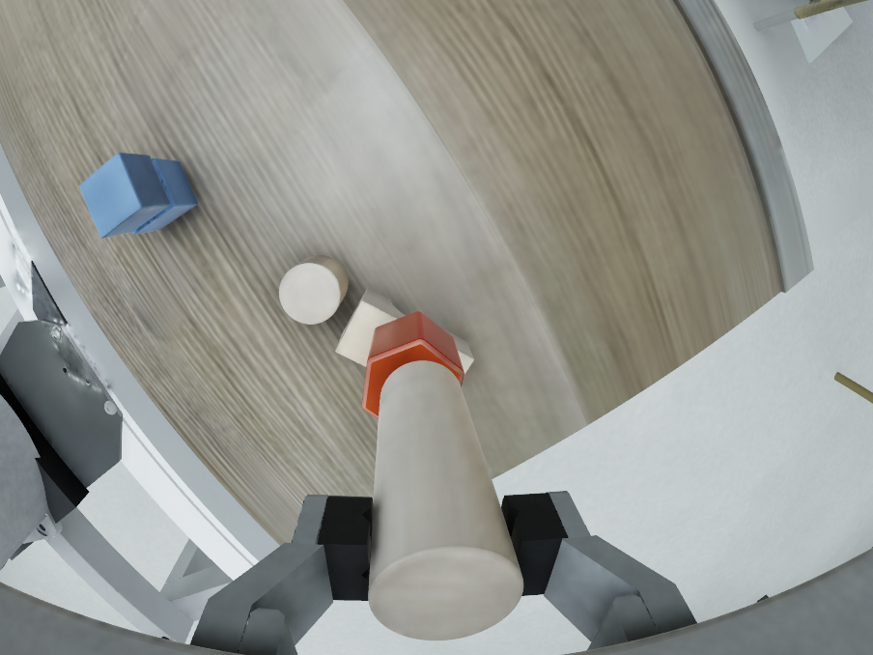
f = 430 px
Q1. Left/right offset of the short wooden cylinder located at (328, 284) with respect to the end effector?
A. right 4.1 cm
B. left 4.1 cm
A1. B

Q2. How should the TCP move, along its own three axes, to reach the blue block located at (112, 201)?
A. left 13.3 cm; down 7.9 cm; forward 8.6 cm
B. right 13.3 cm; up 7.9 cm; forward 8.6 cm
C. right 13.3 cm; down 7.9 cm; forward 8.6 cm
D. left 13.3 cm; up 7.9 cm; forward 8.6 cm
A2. D

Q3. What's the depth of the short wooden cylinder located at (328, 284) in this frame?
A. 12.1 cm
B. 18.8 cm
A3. B

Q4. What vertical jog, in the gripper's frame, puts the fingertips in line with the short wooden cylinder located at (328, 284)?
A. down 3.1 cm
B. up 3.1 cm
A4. B

